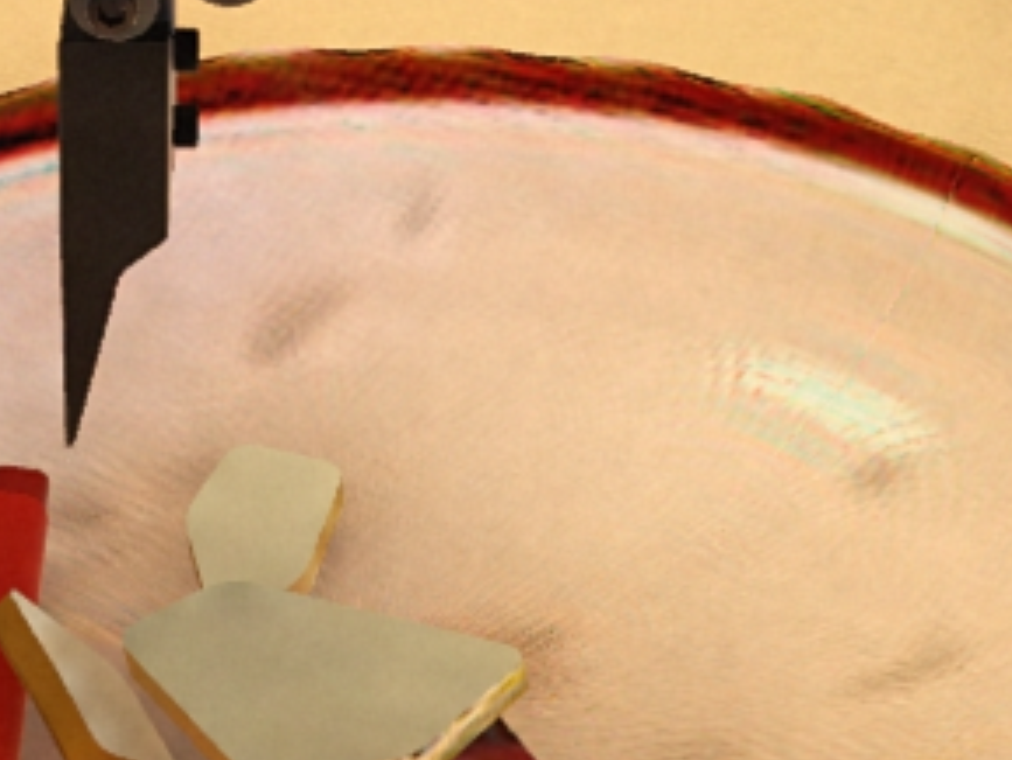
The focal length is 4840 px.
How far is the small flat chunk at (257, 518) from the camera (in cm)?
62.6
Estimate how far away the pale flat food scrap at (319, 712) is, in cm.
57.5
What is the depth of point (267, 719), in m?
0.545
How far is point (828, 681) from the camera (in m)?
0.587
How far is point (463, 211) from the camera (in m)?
0.657
